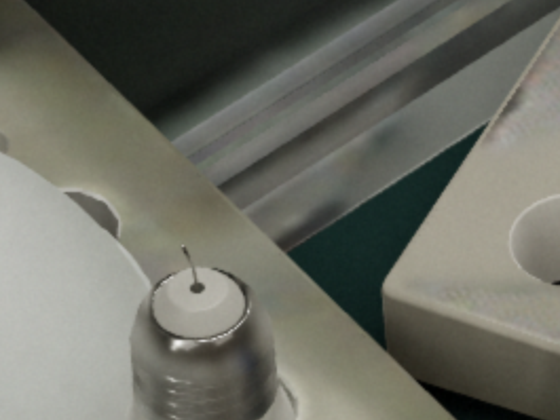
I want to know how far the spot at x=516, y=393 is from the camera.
Around 894 mm.
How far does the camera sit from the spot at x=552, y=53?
Around 939 mm.
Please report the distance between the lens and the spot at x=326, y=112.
Around 974 mm.
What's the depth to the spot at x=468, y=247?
Around 899 mm.
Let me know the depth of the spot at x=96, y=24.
Around 1018 mm.
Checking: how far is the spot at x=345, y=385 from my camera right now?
Around 871 mm.
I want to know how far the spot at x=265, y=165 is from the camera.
Around 967 mm.
